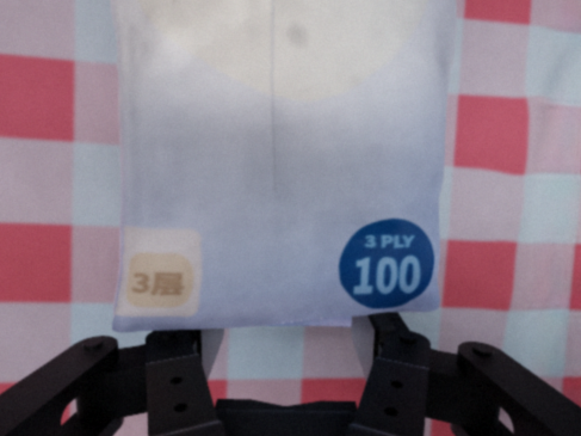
Next: the spot at [338, 337] or the spot at [420, 202], which is closer to the camera? Answer: spot at [420, 202]
I'd like the distance from the camera to the spot at [190, 145]. (Unit: inches) Number only. Answer: 3.9
How much distance separates the camera from the spot at [284, 373]? (Unit: inches) Number only. Answer: 8.2
I want to know how far the spot at [258, 312] is from the camera. (Unit: inches) Number only. Answer: 4.2
Measure how far the spot at [284, 373] and the spot at [322, 103] are from each other. (Unit: inches) Number only. Answer: 6.3
Find the distance between the spot at [322, 103] and the camera. (Unit: inches) Number only. Answer: 4.0
How far do you reckon the spot at [258, 312] is from the spot at [190, 145]? (Unit: inches) Number only. Answer: 1.9
Camera-to-spot at [444, 374] range? (Unit: inches) Number only. Answer: 4.0
